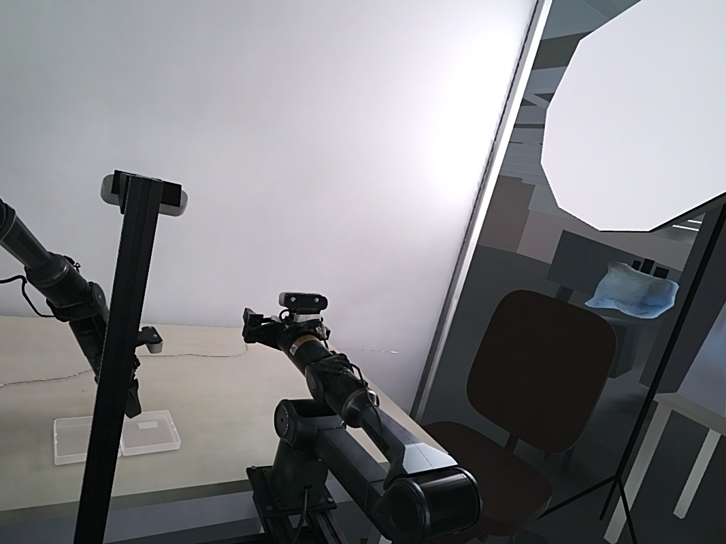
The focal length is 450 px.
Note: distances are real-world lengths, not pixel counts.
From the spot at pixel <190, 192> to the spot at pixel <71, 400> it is 61 centimeters.
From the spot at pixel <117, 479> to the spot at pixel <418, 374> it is 135 centimeters.
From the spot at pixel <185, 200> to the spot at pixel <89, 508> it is 37 centimeters.
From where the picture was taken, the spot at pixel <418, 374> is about 190 centimeters away.
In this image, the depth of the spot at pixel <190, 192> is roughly 125 centimeters.
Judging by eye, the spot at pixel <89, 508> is 51 centimeters from the camera.
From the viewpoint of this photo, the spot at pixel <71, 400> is 86 centimeters away.
